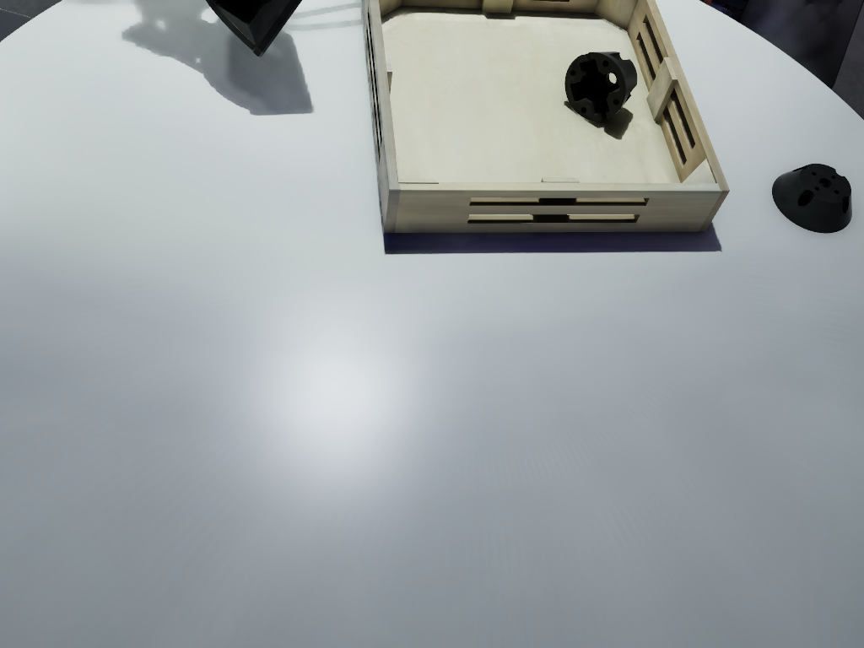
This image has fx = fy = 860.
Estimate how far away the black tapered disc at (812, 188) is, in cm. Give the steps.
True span ≈ 6.3 cm
Edges: (812, 163), (812, 230)
Span in pixels = 230 - 163 = 67 px
Distance = focal length * true span / span in pixels = 860 * 6.3 / 67 = 80.9 cm
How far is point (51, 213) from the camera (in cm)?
66.9
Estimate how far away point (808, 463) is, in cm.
62.9
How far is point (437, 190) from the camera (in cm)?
66.3
